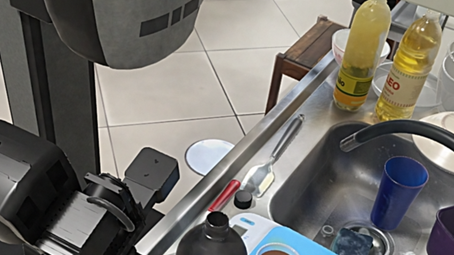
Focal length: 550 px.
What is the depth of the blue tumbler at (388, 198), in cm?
107.9
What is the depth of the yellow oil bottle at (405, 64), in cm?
104.2
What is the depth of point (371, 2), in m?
1.035
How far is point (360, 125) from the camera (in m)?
1.159
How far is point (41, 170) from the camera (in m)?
0.462
